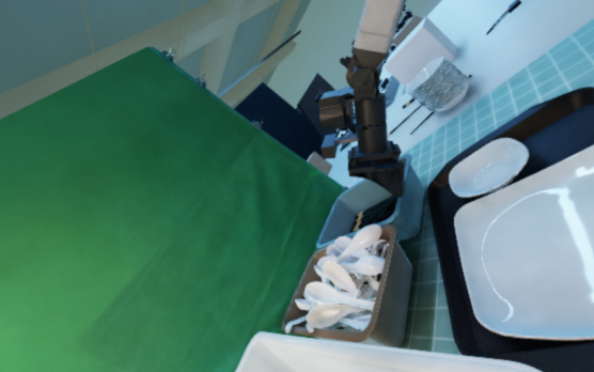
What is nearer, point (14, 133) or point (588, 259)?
point (588, 259)

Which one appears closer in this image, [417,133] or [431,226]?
[431,226]

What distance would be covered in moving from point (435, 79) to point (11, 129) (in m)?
1.06

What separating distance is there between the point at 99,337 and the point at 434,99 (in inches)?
39.97

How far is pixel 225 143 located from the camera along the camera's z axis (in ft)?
2.41

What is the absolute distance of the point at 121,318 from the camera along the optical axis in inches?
17.84

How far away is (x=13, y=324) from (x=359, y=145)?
0.69 m

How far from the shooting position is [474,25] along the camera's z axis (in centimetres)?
111.9

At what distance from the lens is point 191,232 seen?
0.58 meters

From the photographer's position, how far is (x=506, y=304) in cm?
32.4

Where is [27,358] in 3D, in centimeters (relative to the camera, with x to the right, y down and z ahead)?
(-44.9, 28.7, 37.3)

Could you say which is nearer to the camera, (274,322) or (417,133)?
(274,322)

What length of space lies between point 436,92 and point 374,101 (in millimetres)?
446

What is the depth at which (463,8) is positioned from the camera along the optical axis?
144.8 centimetres

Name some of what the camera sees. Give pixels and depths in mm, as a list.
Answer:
- white spoon [327,293]: 501 mm
- white dish [489,174]: 494 mm

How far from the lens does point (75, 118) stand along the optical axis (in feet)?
1.83

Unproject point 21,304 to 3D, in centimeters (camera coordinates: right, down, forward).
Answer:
(-48.2, 20.7, 39.5)

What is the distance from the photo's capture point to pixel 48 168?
0.49m
